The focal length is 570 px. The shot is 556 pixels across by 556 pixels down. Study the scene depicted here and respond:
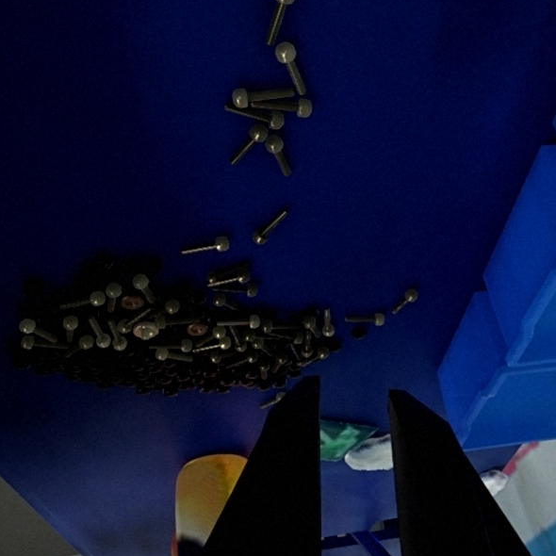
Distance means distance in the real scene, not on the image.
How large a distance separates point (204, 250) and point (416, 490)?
16.8 centimetres

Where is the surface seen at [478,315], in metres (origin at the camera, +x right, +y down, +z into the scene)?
(0.103, 0.018, 0.290)

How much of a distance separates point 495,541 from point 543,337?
7.92 inches

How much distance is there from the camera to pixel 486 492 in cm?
9.0

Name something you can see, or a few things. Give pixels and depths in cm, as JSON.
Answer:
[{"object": "green small packet", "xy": [333, 447], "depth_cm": 42.5}]

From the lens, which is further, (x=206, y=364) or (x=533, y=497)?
(x=533, y=497)

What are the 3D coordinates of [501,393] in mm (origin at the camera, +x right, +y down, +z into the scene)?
(137, 69, 352)

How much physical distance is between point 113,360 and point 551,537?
0.493 m

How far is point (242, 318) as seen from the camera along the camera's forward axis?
0.923 ft

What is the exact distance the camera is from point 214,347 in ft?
0.968

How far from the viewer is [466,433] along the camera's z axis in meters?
0.316

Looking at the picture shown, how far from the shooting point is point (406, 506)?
0.098 m

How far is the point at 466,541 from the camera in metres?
0.076

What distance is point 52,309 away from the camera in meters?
0.263

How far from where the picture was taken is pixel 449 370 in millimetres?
337

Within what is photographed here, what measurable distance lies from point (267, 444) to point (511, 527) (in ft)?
0.122
